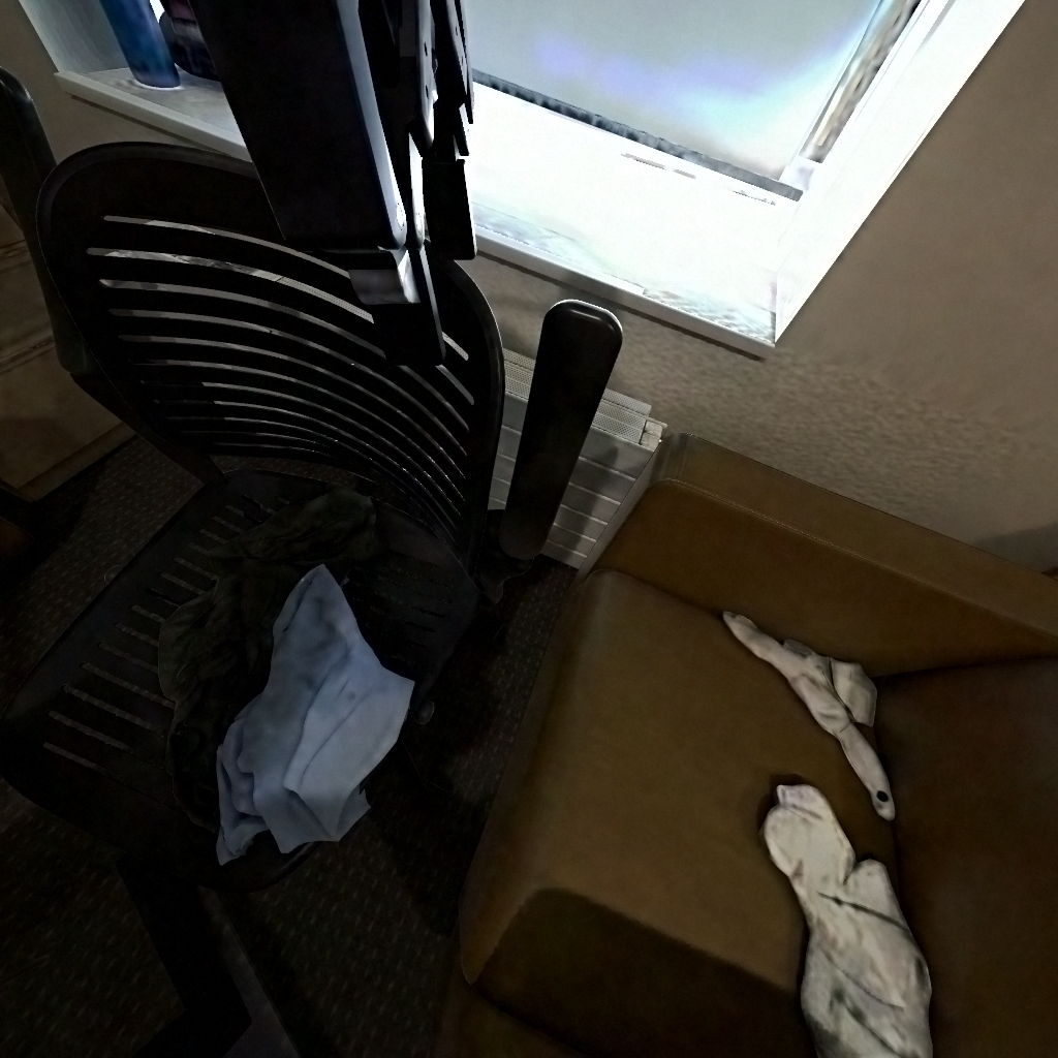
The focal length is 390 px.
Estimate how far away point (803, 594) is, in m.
0.578
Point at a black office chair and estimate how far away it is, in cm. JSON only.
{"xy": [95, 189], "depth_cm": 33.1}
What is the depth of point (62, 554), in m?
0.975
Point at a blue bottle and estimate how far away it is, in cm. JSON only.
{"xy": [130, 25], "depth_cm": 62.5}
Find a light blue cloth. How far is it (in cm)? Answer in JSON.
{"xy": [289, 791], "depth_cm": 40.0}
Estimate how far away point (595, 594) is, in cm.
69.1
